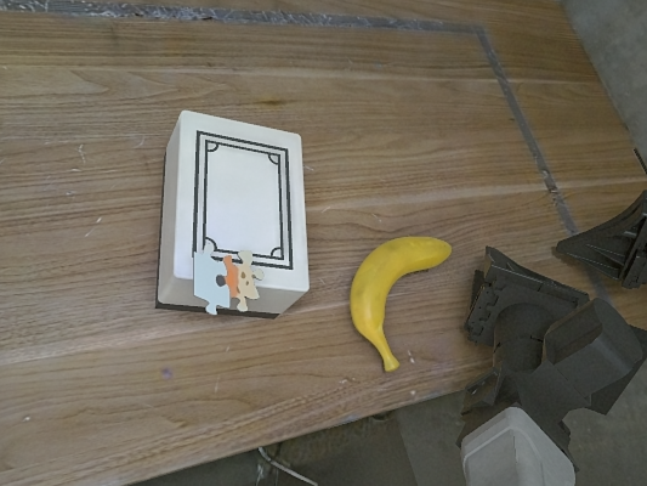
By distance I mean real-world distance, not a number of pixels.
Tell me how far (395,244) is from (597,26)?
0.64 metres

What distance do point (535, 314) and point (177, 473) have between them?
0.98 meters

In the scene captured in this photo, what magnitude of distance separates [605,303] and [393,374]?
0.21m

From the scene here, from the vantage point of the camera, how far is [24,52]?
592 mm

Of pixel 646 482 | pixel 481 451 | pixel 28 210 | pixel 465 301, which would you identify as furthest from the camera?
pixel 646 482

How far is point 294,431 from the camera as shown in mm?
552

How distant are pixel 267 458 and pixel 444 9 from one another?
879 mm

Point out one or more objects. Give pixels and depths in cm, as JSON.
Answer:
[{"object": "yellow banana", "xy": [407, 252], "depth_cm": 64.8}]

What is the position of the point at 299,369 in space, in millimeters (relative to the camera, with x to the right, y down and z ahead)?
(-23, 119, 579)

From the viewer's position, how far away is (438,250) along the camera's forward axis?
673mm

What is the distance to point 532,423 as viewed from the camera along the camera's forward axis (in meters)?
0.44

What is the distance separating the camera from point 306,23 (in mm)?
778

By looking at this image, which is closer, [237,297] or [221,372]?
[237,297]

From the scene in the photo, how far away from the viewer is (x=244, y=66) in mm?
705

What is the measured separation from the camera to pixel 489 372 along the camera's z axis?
49.5 centimetres

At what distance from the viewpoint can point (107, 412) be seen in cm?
49.2

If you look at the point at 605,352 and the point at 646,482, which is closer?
the point at 605,352

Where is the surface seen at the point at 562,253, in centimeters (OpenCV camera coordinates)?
(29.5, 1.3, 77.3)
